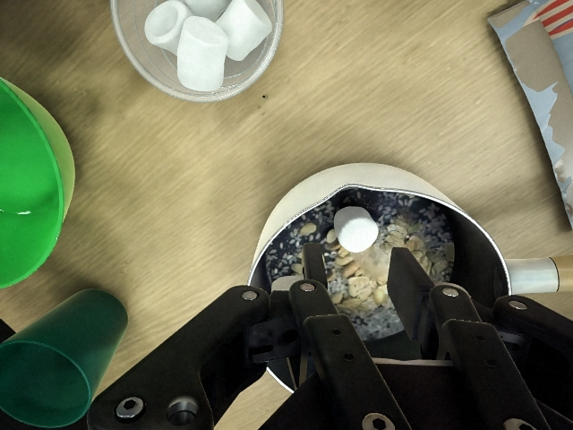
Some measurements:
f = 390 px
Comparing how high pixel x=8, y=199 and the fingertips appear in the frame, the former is higher.
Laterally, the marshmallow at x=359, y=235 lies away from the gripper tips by 2.0 cm to the right.
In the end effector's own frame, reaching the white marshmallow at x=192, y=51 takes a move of 8.2 cm to the left, 9.2 cm up and 7.8 cm forward.
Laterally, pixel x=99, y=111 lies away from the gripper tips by 16.8 cm to the left.
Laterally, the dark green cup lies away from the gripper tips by 22.4 cm to the left.
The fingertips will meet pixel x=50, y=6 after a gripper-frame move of 19.1 cm to the left, 12.4 cm up and 13.9 cm forward.
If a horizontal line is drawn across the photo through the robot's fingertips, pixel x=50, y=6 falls above it.
